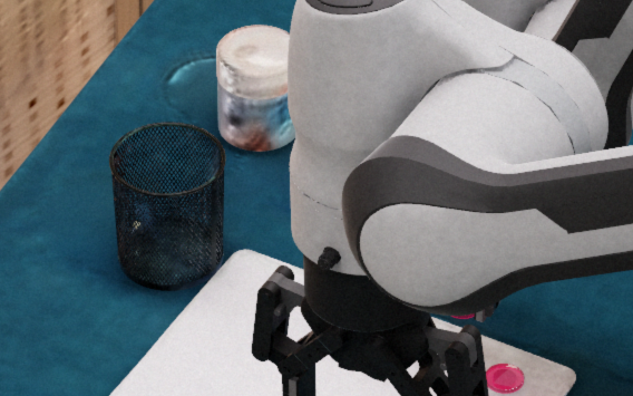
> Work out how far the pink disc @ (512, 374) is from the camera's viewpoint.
237 centimeters
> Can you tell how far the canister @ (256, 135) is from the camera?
257 centimeters
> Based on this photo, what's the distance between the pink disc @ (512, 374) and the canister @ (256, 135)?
34 centimeters
